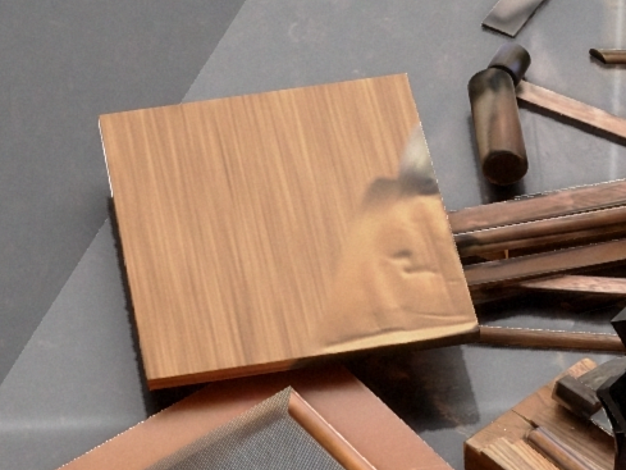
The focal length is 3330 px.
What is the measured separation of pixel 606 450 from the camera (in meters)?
2.693

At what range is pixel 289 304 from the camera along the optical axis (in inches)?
110.24

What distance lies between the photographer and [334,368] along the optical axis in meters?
2.779

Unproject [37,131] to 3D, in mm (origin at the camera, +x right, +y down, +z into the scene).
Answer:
(-252, -95, 3050)

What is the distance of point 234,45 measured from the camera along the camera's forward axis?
312.7 centimetres

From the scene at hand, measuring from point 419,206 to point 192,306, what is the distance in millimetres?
224

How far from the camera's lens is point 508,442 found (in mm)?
2699

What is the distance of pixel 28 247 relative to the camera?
9.651ft

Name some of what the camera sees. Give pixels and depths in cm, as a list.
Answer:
- wooden slab (342, 174): 291.1 cm

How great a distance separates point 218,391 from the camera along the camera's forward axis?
2.765 meters

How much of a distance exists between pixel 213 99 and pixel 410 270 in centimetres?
34.2

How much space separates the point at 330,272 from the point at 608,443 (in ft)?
0.960

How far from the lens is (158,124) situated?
296.5 centimetres

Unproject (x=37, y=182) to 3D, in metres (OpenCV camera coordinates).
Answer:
(-0.248, -0.047, 3.001)

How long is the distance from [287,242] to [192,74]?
0.999 feet
